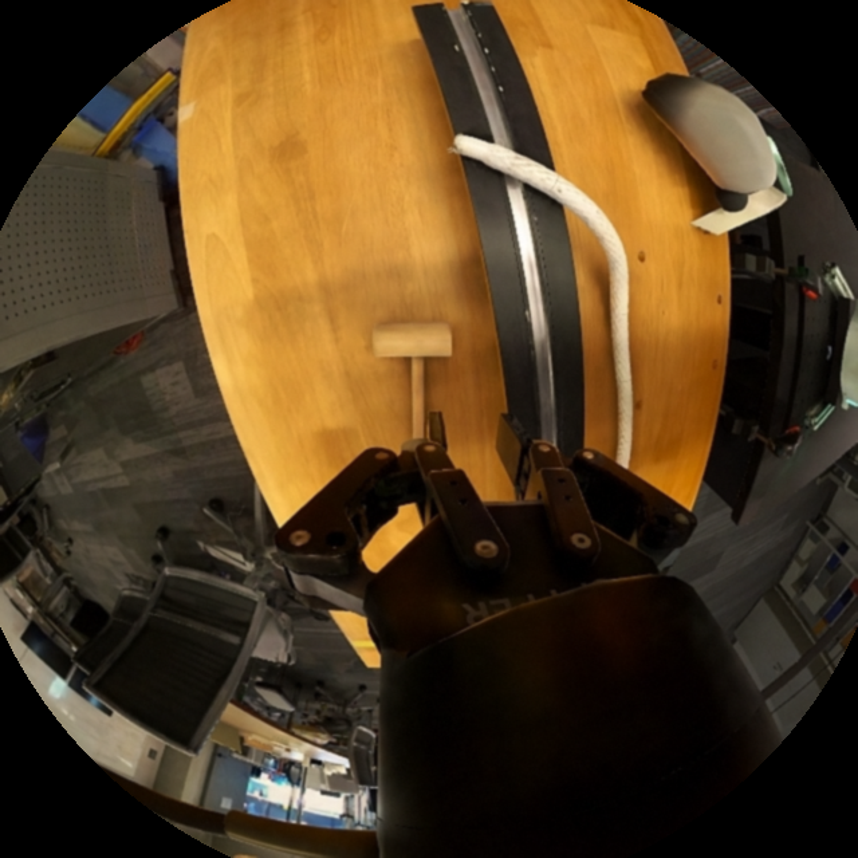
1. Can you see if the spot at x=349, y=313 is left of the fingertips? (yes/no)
yes
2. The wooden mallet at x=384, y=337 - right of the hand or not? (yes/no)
no
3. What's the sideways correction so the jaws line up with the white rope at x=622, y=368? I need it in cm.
17 right
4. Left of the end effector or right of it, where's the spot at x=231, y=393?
left
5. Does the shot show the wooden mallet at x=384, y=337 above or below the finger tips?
above
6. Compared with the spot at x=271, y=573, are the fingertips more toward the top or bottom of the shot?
top
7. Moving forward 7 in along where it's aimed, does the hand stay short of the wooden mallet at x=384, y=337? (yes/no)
no
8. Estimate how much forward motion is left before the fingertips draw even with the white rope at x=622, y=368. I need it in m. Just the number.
0.11
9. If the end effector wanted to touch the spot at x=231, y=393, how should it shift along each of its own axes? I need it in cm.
22 left, then 2 down, then 14 forward
